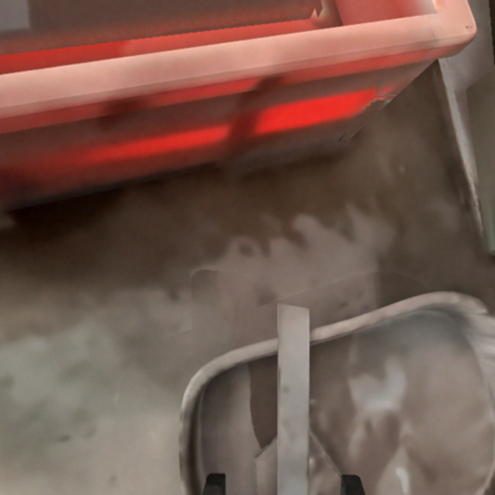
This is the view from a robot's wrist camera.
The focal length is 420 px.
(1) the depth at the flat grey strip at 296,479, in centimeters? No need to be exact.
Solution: Along the camera's viewing axis, the flat grey strip is 21 cm out.
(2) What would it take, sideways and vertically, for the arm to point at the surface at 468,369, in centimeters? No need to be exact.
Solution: Along its own axes, the gripper should go toward the surface at 468,369 by 12 cm right and 1 cm up.
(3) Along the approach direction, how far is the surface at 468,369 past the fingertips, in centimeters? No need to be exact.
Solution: In the gripper's forward direction, the gap from the tips to the surface at 468,369 measures 10 cm.
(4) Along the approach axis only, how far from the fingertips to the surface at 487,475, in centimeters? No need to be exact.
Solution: Looking down the gripper's axis, the fingertips are behind the surface at 487,475 by 8 cm.
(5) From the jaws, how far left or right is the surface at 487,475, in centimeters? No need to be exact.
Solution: Taken left-right from the claw, the surface at 487,475 is located 13 cm right.
